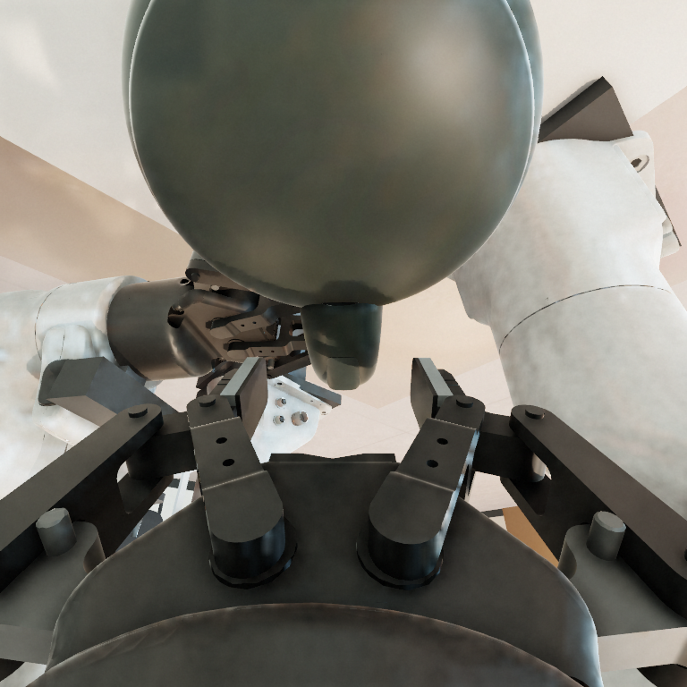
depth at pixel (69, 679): 1 in.
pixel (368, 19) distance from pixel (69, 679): 4 in.
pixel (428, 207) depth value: 4 in.
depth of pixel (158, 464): 4 in.
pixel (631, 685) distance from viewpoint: 5 in.
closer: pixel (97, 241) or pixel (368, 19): Pixel (368, 19).
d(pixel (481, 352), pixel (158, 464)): 79 in.
